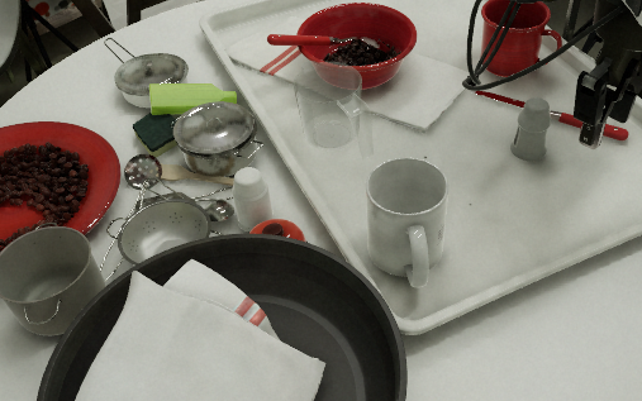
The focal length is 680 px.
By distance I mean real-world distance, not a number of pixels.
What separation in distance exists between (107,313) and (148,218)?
136mm

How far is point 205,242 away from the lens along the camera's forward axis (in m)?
0.683

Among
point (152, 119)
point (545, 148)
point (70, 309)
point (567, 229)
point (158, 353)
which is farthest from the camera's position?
point (152, 119)

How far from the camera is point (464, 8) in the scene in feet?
3.481

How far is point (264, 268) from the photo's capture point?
0.700m

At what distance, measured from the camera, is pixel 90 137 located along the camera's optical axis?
87.0 centimetres

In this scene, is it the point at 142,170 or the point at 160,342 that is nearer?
the point at 160,342

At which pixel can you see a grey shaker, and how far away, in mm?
(529,135), 788 mm

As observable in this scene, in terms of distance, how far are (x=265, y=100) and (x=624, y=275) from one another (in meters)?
0.507

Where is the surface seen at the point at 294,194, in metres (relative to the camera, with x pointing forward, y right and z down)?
(0.807, -0.031, -0.007)

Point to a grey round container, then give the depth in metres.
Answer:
[34, 273], 0.727 metres

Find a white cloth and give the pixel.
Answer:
[163,380]

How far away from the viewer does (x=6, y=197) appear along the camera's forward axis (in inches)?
32.13

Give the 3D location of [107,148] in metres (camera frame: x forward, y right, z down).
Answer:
(0.851, -0.264, -0.064)

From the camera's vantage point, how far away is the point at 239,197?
0.735 meters

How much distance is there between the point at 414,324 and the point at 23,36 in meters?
1.747

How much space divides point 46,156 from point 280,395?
1.559 ft

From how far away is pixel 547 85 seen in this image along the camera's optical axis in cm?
91.1

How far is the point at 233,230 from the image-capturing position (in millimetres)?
773

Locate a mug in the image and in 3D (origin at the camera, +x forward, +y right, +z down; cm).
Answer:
[402, 195], at (72.5, 8.7, -0.5)

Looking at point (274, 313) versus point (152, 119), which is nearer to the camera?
point (274, 313)
